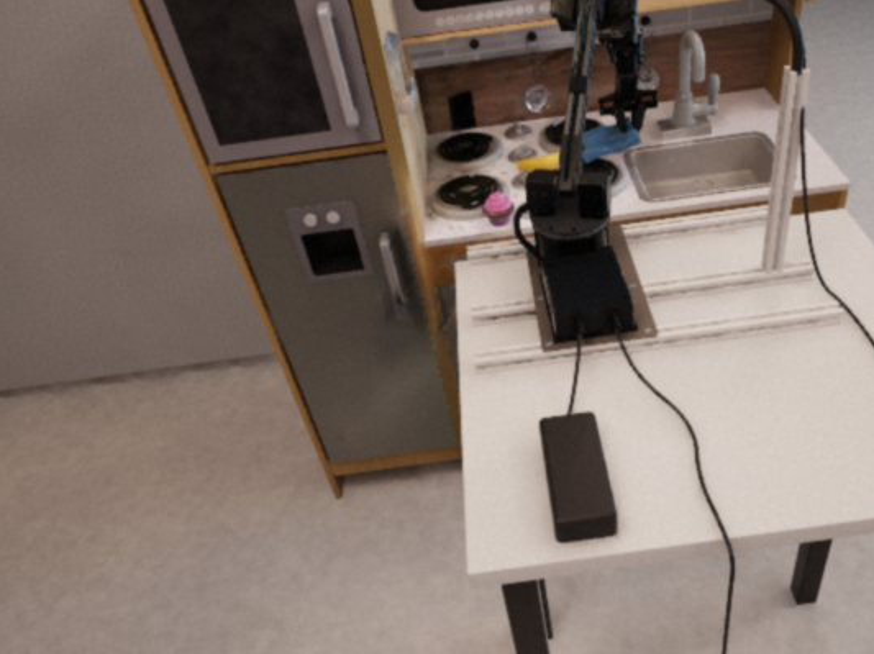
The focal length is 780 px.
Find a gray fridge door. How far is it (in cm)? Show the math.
Position in the image: (307, 261)
Edge pixels: (275, 325), (419, 291)
Apparent size = sqrt((419 - 275)^2 + (325 - 291)^2) = 148 px
Real size ≈ 25.4 cm
Distance = focal length * real size / apparent size = 780 * 25.4 / 148 = 133.9 cm
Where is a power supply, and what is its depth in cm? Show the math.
Position in the image: (581, 499)
Edge pixels: (546, 481), (607, 472)
Apparent size = sqrt((607 - 546)^2 + (481 - 472)^2) = 62 px
Real size ≈ 5.7 cm
Distance = focal length * real size / apparent size = 780 * 5.7 / 62 = 71.7 cm
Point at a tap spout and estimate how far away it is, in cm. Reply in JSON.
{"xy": [699, 54], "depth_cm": 126.5}
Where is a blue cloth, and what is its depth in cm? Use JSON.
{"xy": [615, 140], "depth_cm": 134.5}
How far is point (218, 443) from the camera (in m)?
1.790
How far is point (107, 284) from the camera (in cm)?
178.9
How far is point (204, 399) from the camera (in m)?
1.911
